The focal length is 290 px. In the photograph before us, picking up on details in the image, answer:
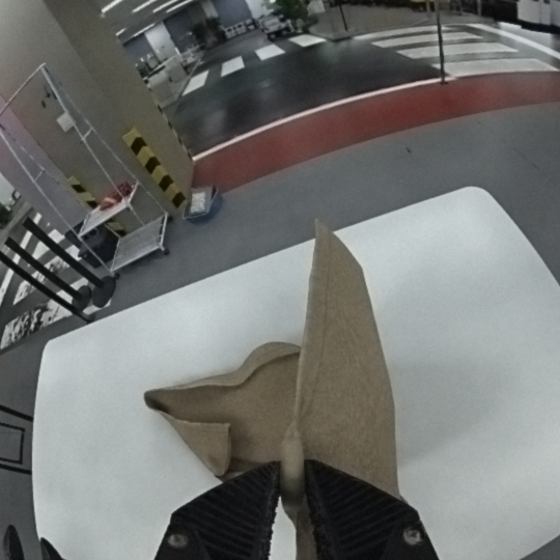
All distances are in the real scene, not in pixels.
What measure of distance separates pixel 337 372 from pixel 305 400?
0.039 meters

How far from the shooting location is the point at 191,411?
38.4cm

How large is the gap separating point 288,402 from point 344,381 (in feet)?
0.680

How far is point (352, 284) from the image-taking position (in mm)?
235

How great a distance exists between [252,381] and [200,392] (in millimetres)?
85

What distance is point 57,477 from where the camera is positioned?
0.397 meters

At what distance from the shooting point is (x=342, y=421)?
14.2 cm

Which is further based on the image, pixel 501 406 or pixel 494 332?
pixel 494 332

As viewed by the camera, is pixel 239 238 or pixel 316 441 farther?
pixel 239 238

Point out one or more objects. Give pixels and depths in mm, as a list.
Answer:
- rack [122, 205]: 1676 mm

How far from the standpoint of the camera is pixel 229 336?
0.456 metres

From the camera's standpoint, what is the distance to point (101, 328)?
58.1 centimetres

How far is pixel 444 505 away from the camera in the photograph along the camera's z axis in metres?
0.225

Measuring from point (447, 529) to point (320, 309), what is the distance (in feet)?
1.093

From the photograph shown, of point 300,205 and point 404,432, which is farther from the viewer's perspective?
point 300,205

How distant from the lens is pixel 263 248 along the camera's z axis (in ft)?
5.421

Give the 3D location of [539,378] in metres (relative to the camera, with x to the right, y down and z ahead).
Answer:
(0.345, 0.136, 0.252)

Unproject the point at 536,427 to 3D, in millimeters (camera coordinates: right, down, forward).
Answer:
(324, 195, 223)
